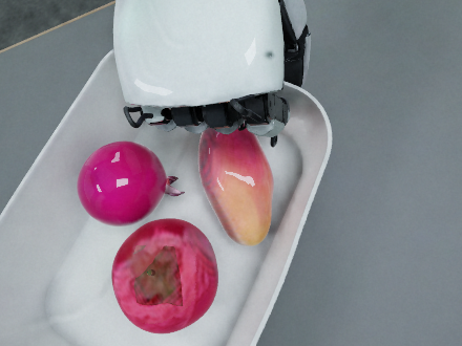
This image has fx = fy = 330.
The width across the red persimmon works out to 8 centimetres.
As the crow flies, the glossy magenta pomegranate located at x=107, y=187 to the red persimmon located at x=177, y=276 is 9 centimetres.
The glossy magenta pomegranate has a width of 7 centimetres.
